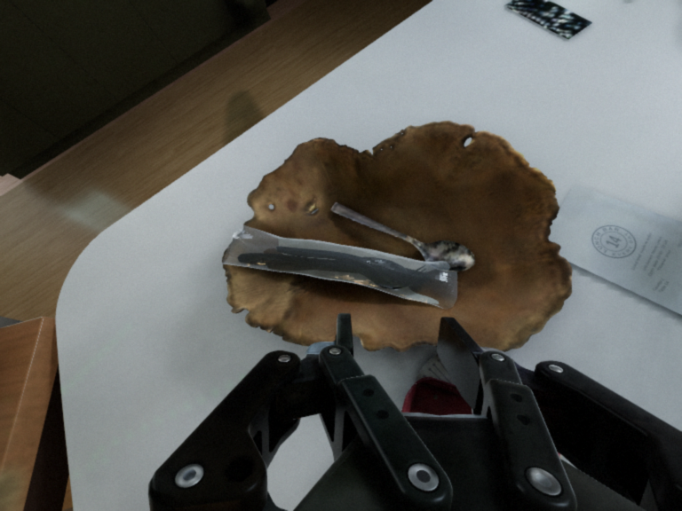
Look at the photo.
**From where this photo was taken, how far away is the black flat strip at column 570, row 20, in centimetres?**
39.4 cm

**Is the plastic packaging at column 279, row 258 less than 20 cm out from the lens?**
No

**Work out which of point column 600, row 147 and point column 638, row 297 is closer to the camera.**
Point column 638, row 297

**Of point column 142, row 300 and point column 506, row 187, which has the smaller depth?**
Point column 506, row 187

**What depth does the camera see the silver spoon at column 432, row 252 at, in centimetres?**
31.2 cm

**Is it more than 62 cm from the camera to point column 108, row 338?**
No

**I'm wondering how far point column 600, row 147 is from point column 142, row 300. Give it in centimetres.**
56.1 cm

**Guess how far point column 275, row 348 is from the lens. Give it in centimetres.**
32.8 cm

